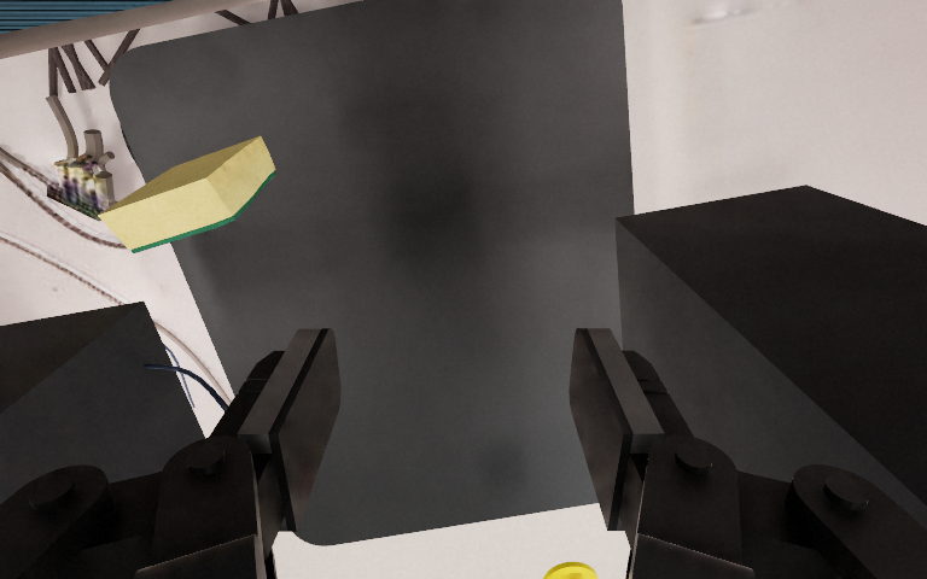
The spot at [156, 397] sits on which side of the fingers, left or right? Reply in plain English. left
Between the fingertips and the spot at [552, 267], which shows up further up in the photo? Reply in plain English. In the photo, the spot at [552, 267] appears further up.
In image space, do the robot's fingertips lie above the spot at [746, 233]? No.
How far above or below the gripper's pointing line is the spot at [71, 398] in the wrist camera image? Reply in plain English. Nudge it 13.1 centimeters down.
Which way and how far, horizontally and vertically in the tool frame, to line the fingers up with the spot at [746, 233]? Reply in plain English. Move 17.4 centimeters right and 4.2 centimeters down.
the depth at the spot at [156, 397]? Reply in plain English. Around 40.1 centimeters.
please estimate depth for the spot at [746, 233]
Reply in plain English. Roughly 32.5 centimeters.
